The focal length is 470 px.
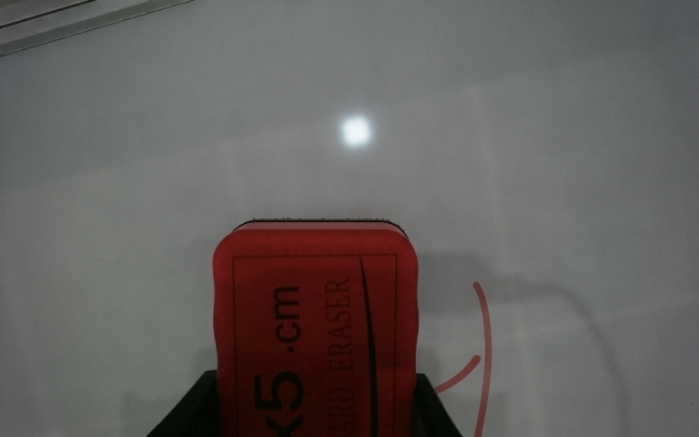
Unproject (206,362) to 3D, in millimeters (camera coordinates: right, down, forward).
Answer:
(-65, 65, 211)

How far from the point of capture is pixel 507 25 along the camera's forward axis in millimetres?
196

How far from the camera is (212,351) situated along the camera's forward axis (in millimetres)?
210

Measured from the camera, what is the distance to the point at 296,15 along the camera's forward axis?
0.195 metres

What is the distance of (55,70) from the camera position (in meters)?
0.197

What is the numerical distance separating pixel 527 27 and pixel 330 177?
104 mm

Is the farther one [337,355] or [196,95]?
[196,95]

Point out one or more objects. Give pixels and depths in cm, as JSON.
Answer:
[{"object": "red eraser", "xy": [352, 316], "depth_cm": 12.7}]

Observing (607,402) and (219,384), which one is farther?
(607,402)

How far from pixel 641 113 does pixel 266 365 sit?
0.608 ft

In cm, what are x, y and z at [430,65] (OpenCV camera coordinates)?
(3.4, -6.5, 19.8)

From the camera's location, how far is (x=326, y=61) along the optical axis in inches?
7.77

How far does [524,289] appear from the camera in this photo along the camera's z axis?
20.8 centimetres

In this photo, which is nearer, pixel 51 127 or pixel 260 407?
pixel 260 407

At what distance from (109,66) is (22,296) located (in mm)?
108

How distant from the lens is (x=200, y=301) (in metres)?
0.208

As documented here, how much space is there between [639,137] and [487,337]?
0.109m

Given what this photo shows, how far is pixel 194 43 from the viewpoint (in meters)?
0.196
